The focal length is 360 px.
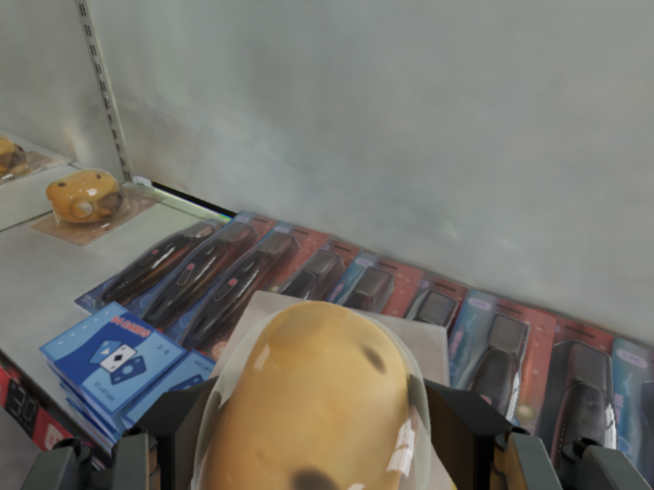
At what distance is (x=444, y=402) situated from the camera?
0.362 ft

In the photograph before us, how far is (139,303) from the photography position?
34.6 cm

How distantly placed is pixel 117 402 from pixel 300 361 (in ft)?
0.53

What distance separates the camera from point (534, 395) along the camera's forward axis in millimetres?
276

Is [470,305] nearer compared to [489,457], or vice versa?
[489,457]

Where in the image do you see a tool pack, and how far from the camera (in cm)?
(187, 276), 34.7 cm

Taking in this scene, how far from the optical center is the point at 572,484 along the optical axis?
80 mm

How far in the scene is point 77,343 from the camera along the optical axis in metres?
0.24

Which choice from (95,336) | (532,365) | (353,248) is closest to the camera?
(95,336)

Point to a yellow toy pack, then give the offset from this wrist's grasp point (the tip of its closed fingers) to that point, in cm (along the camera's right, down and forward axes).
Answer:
(79, 201), offset (-33.9, -11.6, 31.7)

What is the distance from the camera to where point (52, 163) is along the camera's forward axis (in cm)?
68.1

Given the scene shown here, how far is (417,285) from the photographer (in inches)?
14.35

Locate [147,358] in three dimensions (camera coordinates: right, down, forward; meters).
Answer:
(-0.124, 0.078, 0.236)

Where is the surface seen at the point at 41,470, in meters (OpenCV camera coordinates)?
(-0.049, 0.039, 0.058)

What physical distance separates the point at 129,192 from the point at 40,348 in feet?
1.39

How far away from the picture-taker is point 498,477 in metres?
0.08

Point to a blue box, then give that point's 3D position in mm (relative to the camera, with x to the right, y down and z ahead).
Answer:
[102, 360], at (-154, 79, 232)

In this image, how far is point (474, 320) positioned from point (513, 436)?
27.4 centimetres

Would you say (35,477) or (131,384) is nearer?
(35,477)

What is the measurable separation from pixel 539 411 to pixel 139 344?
29.0 cm
